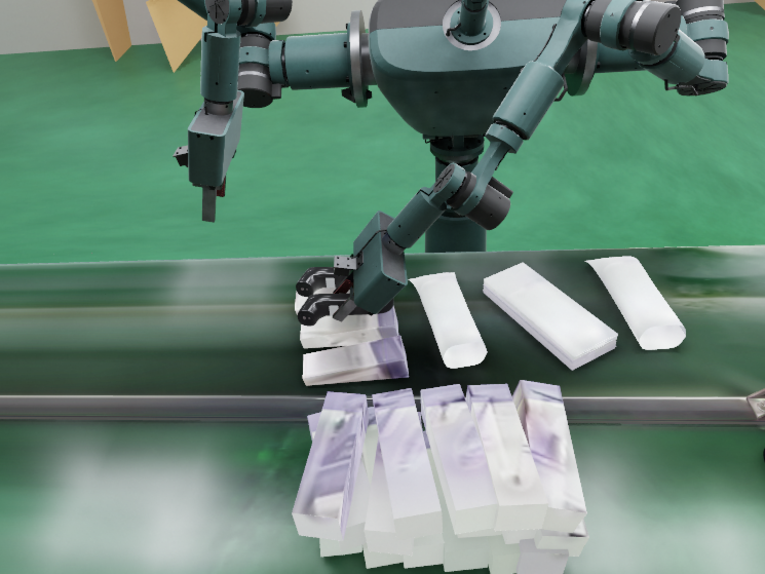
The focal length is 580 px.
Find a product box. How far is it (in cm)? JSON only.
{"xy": [416, 468], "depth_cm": 62.1}
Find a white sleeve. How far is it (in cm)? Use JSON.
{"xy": [635, 305], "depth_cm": 91.0}
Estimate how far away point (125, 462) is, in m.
0.82
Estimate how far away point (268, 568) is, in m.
0.68
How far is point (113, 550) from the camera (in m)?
0.71
